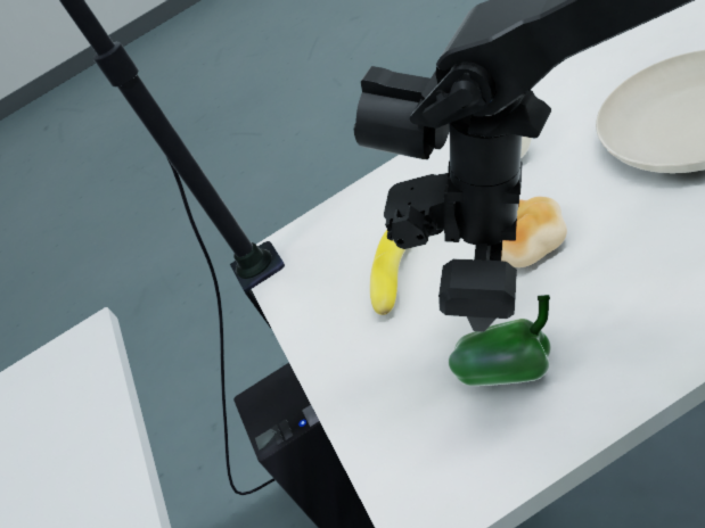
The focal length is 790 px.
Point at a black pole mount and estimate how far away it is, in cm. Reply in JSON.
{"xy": [257, 260], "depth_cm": 106.8}
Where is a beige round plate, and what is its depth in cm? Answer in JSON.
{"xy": [683, 131], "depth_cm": 93.5}
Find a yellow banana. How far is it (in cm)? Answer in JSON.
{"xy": [385, 283], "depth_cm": 92.1}
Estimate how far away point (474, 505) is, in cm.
71.0
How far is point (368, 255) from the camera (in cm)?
101.6
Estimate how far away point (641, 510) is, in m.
1.45
